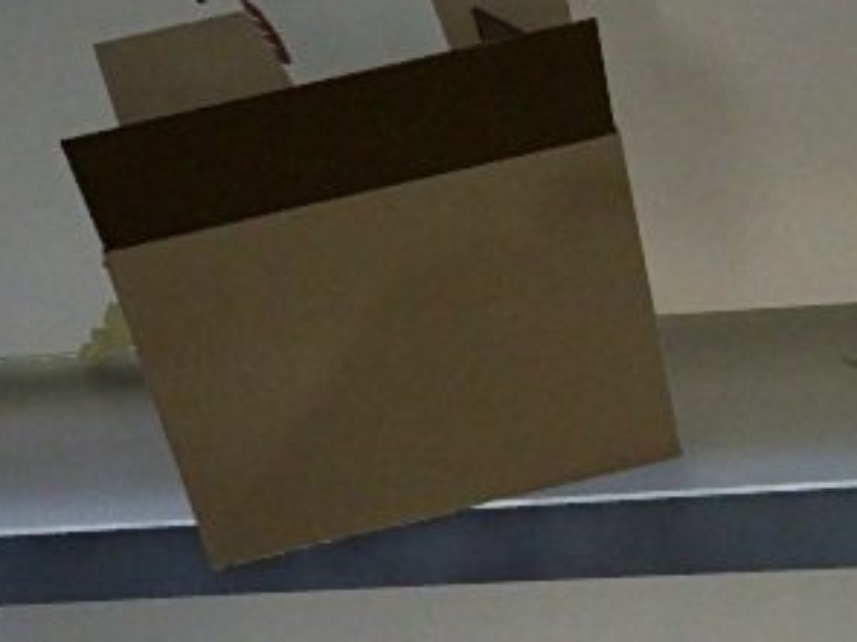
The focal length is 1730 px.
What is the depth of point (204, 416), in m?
0.651
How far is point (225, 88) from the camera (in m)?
0.700
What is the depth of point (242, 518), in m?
0.672
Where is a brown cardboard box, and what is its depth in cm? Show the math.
Location: (297, 332)
Endpoints: (122, 314), (633, 193)
Size in pixels = √((633 − 122)² + (314 − 193)²) = 525 px
True size ≈ 19.1 cm
Distance = focal length × true size ÷ size in pixels = 1730 × 19.1 ÷ 525 = 62.9 cm
